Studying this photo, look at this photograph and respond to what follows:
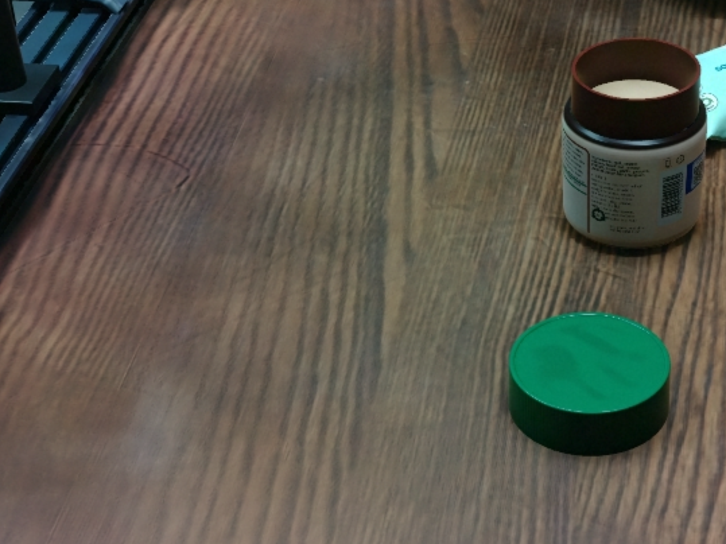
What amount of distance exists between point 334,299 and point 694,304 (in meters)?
0.165

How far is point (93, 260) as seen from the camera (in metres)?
0.825

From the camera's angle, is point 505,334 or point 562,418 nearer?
point 562,418

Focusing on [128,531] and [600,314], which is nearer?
[128,531]

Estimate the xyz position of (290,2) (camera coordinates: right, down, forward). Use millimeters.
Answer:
(-44, -165, 1036)

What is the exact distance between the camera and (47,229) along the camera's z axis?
0.850m

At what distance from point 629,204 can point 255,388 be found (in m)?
0.194

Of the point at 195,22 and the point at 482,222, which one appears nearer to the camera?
the point at 482,222

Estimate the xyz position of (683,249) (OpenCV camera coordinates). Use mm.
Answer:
(152, -11, 801)

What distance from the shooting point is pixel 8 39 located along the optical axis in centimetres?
89.4

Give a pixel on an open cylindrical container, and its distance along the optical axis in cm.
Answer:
(632,88), 80.5 cm

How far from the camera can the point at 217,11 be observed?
3.386 feet

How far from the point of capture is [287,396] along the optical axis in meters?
0.732

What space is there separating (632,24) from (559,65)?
63 millimetres

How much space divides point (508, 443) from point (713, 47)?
13.91 inches

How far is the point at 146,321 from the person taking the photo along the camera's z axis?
0.783 meters

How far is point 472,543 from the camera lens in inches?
25.73

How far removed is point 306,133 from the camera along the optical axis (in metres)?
0.909
